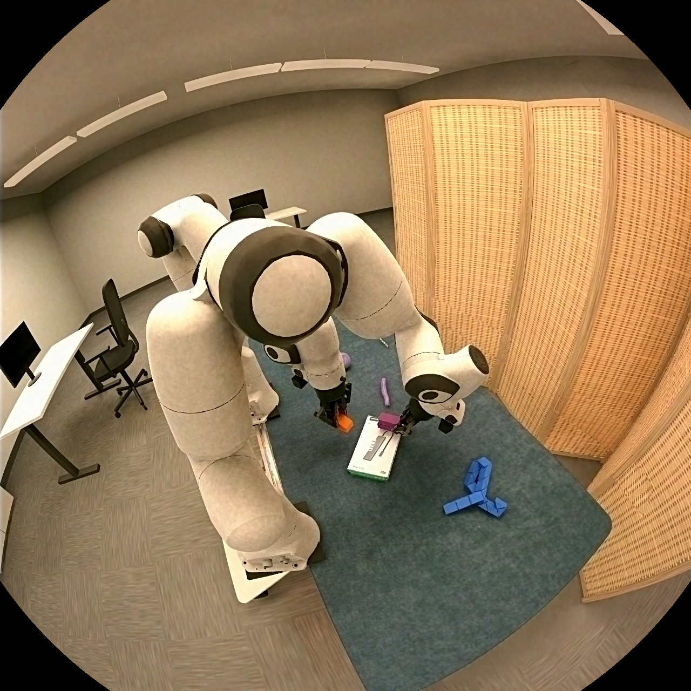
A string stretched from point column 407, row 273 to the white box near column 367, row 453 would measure 140 cm.
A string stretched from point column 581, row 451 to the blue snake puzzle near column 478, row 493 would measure 121 cm.
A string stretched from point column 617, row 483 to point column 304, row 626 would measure 144 cm.
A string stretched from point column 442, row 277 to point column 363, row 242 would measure 135 cm.
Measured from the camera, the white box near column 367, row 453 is 76 cm away.
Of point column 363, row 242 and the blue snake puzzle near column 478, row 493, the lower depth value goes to point column 363, row 242.
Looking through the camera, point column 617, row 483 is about 67 cm away.
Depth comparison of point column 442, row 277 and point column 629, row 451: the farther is point column 442, row 277.
